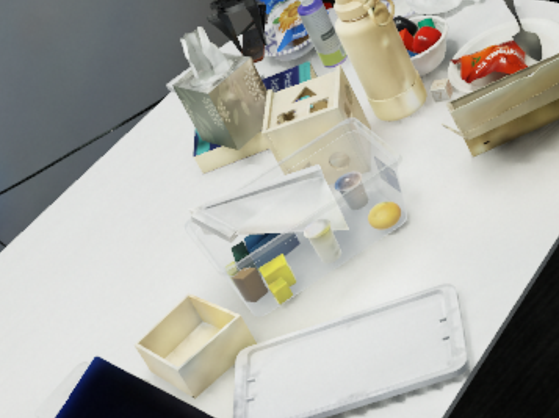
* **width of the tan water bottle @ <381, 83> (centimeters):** 10
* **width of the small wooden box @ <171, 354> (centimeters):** 15
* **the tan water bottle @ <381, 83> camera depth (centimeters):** 240
